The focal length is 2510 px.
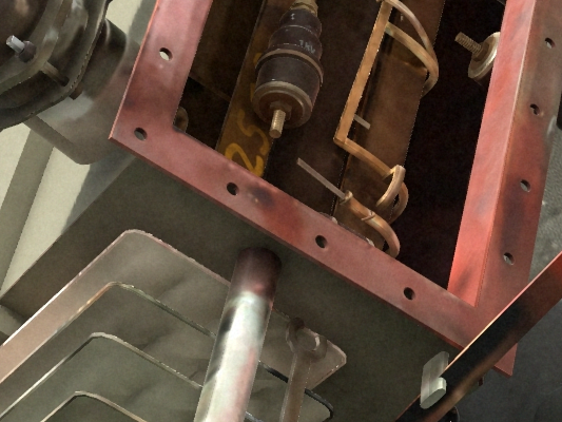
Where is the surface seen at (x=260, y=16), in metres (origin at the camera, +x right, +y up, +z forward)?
(-0.016, 0.157, 2.018)

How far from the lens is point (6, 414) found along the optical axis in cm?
183.2

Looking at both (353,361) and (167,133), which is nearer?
(167,133)

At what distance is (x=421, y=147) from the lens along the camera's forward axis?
2187mm

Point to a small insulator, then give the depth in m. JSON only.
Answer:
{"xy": [288, 38], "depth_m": 1.963}

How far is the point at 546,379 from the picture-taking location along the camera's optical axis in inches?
97.30

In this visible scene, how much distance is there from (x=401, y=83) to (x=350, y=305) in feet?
0.912

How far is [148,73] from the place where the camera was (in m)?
1.784

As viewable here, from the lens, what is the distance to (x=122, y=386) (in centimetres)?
177.7

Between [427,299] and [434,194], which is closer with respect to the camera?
[427,299]

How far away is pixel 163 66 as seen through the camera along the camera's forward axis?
1796 millimetres

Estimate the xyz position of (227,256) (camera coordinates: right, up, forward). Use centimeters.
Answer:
(-4.0, -3.4, 185.6)

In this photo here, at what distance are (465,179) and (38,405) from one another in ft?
1.639

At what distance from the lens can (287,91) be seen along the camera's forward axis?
1.922 metres

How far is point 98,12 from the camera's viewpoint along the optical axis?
1796mm

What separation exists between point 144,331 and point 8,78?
8.16 inches

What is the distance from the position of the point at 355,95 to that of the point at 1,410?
376 millimetres

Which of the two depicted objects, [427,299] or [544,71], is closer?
[427,299]
